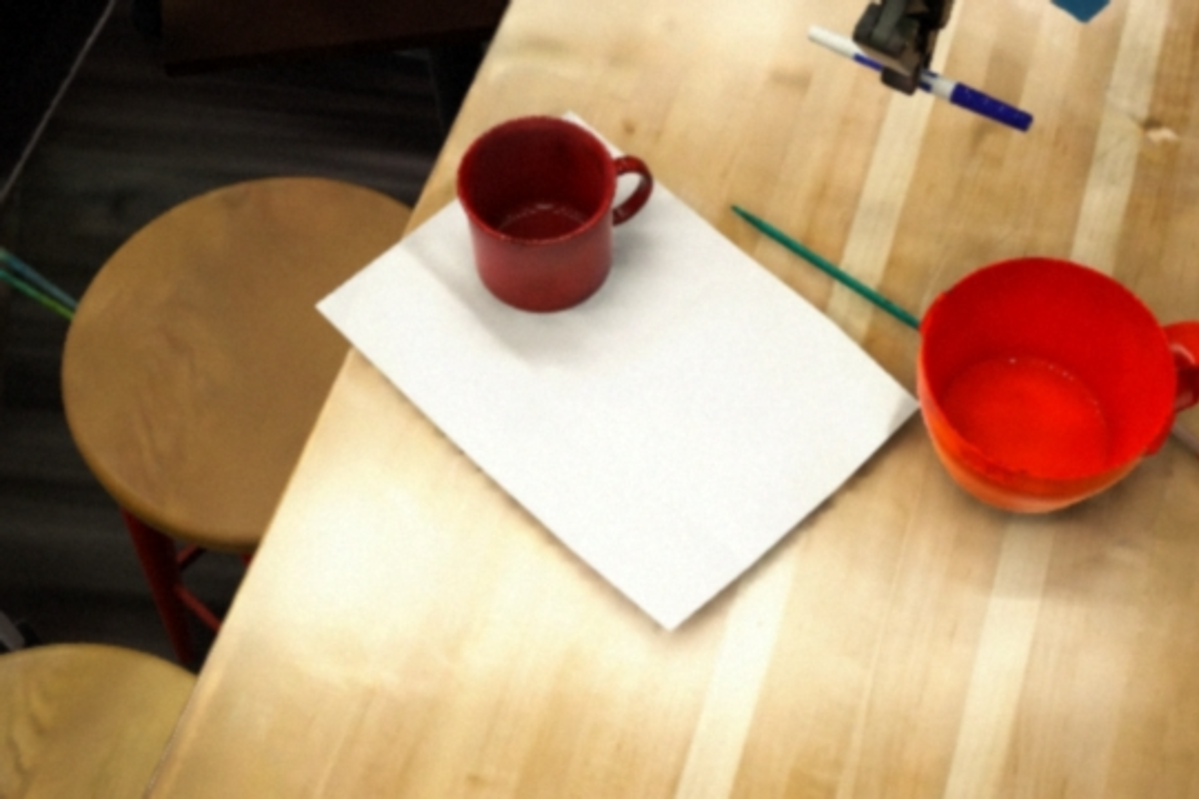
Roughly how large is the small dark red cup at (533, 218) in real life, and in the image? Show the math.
Real size ≈ 11.2 cm
Edge pixels: (493, 297), (582, 126)
Size in the image = √((582 − 493)² + (297 − 126)²) = 193 px
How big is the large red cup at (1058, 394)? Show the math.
Real size ≈ 14.1 cm
Edge pixels: (919, 325), (1161, 446)
Size in the image = √((1161 − 919)² + (446 − 325)²) = 271 px
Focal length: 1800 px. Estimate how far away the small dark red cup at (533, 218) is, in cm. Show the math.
Distance = focal length × real size ÷ size in the image = 1800 × 11.2 ÷ 193 = 104.5 cm
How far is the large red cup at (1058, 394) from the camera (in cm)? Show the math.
Distance = focal length × real size ÷ size in the image = 1800 × 14.1 ÷ 271 = 93.7 cm
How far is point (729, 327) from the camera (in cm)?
105.0
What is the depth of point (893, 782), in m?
0.93
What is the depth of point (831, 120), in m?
1.13
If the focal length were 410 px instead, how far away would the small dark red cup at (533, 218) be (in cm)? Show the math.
Distance = focal length × real size ÷ size in the image = 410 × 11.2 ÷ 193 = 23.8 cm
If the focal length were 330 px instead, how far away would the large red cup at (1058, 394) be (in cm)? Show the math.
Distance = focal length × real size ÷ size in the image = 330 × 14.1 ÷ 271 = 17.2 cm
